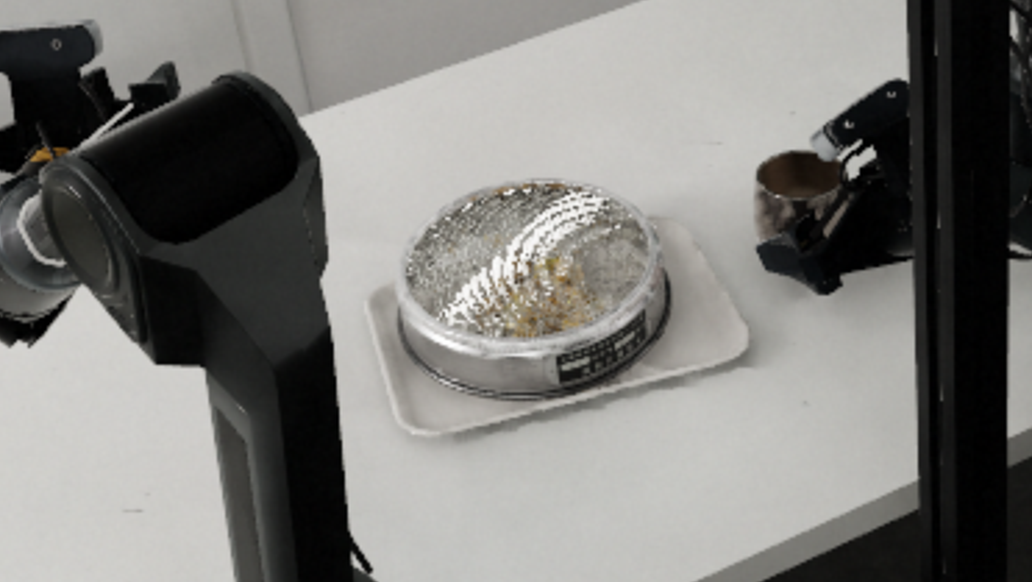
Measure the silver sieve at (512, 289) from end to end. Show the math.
Real size ~ 20.7 cm
Endpoints: (395, 289), (673, 289)
Size in pixels = 673 - 395 = 278 px
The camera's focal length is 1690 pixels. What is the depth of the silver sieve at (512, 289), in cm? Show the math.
Distance from the camera = focal length * real size / size in pixels = 1690 * 20.7 / 278 = 125.8 cm
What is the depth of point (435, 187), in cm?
145.6
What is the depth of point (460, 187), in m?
1.450
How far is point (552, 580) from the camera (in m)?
1.043
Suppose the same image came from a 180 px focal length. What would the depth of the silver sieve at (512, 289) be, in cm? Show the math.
Distance from the camera = focal length * real size / size in pixels = 180 * 20.7 / 278 = 13.4 cm
